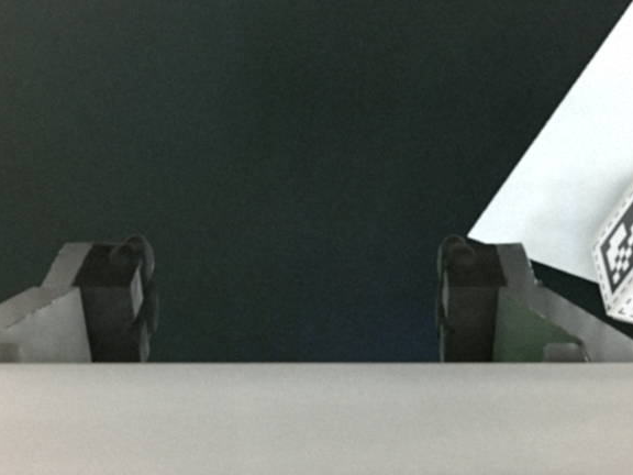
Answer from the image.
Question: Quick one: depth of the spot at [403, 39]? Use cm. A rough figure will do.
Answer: 23 cm

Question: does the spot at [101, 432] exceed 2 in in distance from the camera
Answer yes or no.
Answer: yes

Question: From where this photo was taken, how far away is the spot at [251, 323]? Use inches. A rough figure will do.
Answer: 12 in

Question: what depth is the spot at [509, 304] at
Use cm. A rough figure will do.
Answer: 14 cm

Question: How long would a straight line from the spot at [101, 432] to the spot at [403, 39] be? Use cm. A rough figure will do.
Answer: 15 cm

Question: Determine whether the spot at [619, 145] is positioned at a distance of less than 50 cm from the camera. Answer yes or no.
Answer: yes

